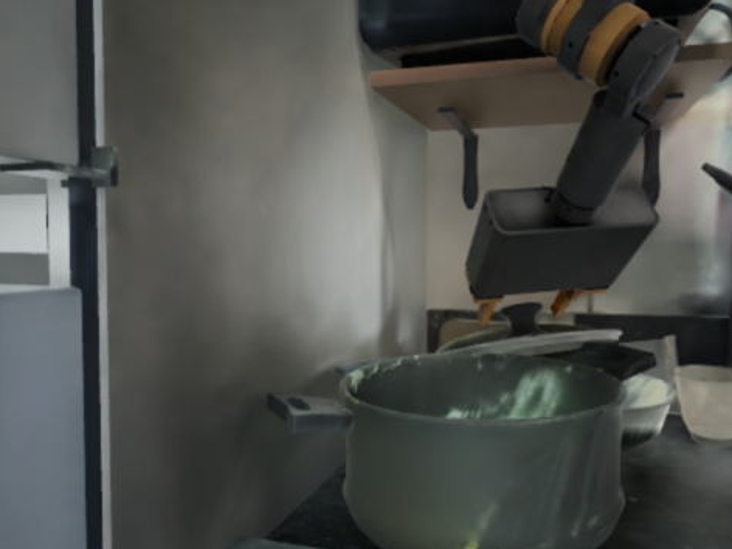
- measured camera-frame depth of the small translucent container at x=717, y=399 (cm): 54.4
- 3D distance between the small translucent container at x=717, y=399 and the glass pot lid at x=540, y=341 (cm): 20.8
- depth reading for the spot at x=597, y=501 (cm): 34.4
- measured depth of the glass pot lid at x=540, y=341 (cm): 49.1
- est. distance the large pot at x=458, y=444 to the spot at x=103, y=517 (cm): 18.1
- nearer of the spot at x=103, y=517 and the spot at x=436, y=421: spot at x=103, y=517
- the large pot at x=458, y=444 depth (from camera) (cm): 32.7
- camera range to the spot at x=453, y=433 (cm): 32.7
